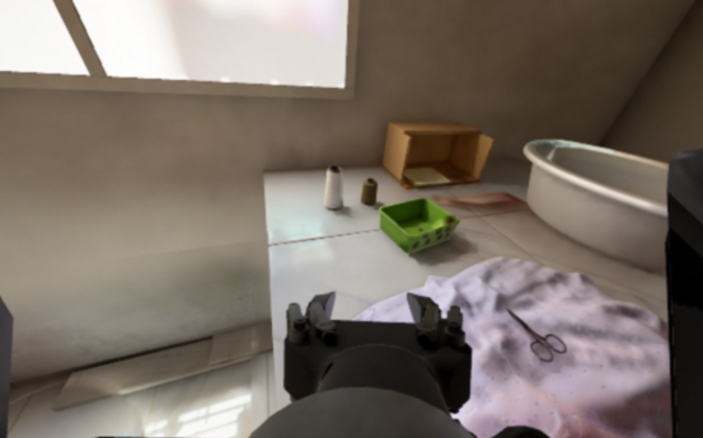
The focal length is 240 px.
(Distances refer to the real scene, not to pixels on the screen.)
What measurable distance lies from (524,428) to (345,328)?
0.083m

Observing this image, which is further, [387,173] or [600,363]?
[387,173]

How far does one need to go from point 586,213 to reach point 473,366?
48.9 centimetres

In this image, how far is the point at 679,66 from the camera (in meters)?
1.028

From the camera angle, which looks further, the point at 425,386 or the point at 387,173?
the point at 387,173

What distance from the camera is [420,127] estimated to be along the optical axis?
78.7 centimetres

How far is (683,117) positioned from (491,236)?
1269mm

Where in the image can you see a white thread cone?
[332, 187]

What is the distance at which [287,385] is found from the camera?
110 millimetres

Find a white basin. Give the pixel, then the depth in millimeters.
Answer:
(607, 180), 775 millimeters

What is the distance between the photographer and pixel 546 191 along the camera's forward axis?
61.2 cm

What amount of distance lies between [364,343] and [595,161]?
1070 millimetres

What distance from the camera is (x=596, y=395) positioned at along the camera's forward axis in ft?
0.847

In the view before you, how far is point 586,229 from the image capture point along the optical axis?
540 mm

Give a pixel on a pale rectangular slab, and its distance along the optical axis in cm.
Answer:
[434,177], 83.4 cm

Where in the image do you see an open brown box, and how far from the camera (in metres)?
(436, 140), 0.917 metres

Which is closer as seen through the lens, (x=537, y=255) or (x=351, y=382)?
(x=351, y=382)

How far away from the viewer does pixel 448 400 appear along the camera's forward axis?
96mm

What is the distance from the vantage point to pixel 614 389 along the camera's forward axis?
0.862 ft

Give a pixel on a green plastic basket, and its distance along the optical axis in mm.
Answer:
(437, 230), 500 mm

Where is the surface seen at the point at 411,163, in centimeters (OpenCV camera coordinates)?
(23.6, -21.4, 93.8)

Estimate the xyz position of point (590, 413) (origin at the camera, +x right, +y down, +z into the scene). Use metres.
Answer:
(0.265, 0.217, 0.245)
